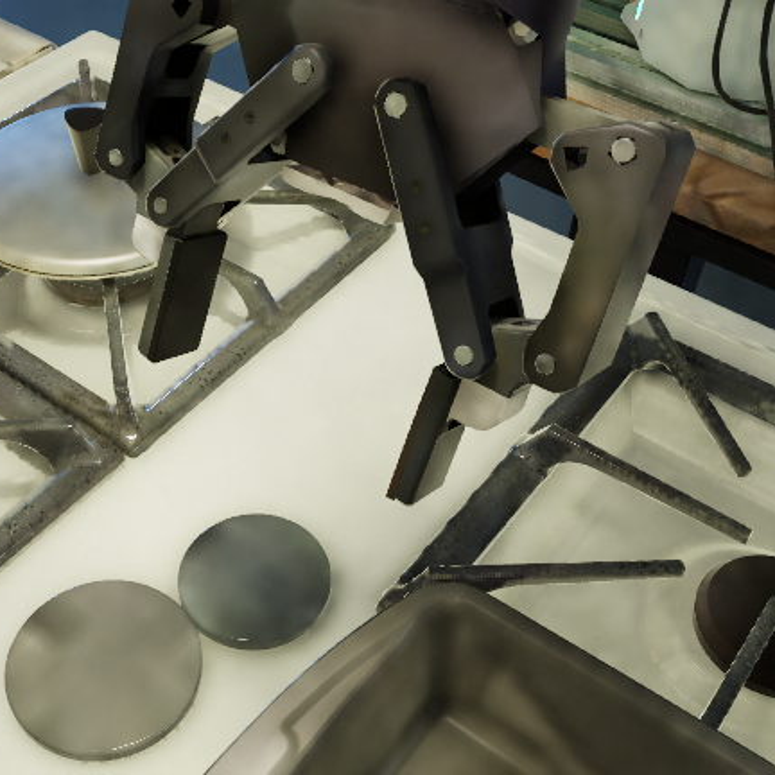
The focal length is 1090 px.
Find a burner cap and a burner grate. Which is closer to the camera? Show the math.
Burner cap: at (97, 686), depth ≈ 43.2 cm
Burner grate: at (644, 345), depth ≈ 55.5 cm
Compare the depths: 43.2 < 55.5
Closer: burner cap
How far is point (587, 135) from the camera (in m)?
0.223
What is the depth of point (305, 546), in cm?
47.9
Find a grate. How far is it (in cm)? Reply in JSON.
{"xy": [87, 460], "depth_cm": 50.9}
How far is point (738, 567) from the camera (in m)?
0.486
